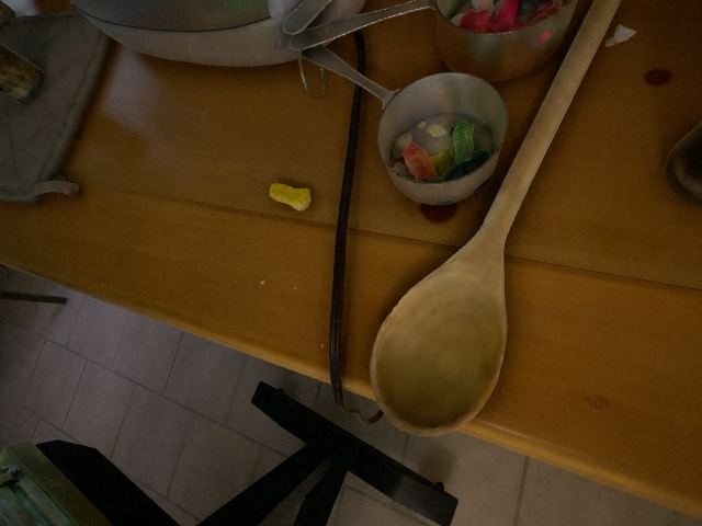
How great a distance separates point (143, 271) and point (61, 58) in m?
0.254

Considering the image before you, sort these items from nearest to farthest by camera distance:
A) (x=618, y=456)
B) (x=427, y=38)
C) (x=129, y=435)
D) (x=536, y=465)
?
1. (x=618, y=456)
2. (x=427, y=38)
3. (x=536, y=465)
4. (x=129, y=435)

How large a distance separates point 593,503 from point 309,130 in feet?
3.589

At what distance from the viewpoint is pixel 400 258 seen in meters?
0.174

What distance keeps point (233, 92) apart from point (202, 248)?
0.404 ft

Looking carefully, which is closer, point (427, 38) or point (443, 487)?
point (427, 38)

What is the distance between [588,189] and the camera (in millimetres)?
154

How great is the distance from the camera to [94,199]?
26.2 centimetres

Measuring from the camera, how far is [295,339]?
181 mm

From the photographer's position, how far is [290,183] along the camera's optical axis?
0.679ft

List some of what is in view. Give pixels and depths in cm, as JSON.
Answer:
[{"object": "red-orange sweet", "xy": [415, 159], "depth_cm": 17.3}, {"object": "metal cup", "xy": [498, 48], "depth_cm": 15.8}, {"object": "black power cord", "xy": [341, 269], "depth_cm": 15.4}, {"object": "wooden spoon", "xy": [446, 309], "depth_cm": 15.0}]

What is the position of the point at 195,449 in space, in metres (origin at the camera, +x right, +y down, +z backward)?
(-0.562, 0.678, -1.149)

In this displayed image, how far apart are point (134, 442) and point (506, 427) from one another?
5.109ft

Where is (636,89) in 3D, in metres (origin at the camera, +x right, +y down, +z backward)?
(0.142, -0.086, -0.157)

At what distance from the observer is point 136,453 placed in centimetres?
122.3

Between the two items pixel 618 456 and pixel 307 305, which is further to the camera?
pixel 307 305

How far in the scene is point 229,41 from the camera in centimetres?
20.6

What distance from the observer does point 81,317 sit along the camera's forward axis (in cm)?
146.6
